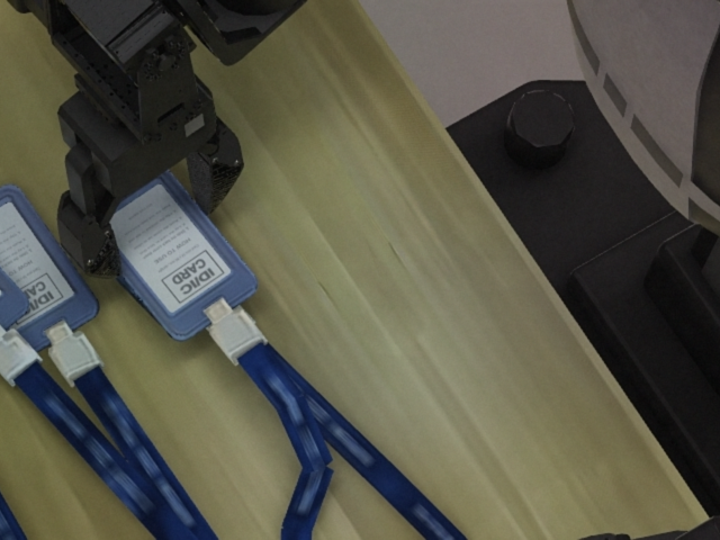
Is the blue lanyard near 123,435 farther from the camera than the point at 550,47, or is it the other way around?
the point at 550,47

Please compute the straight-line distance between the point at 244,312 and the point at 712,354. [meters] Roughly is fine.
~0.6 m

From this vantage point, how far off is the point at 496,51 in meters? Roughly is fine.
~3.1 m

In this picture, how far from the camera is the point at 244,312 in meters? Roughly is fine.
~2.2 m

Say the depth of the point at 172,278. [meters] Roughly is fine.
~2.2 m

How far is the point at 638,253 from where the picture was taken in meters? Roughly is fine.
~2.7 m

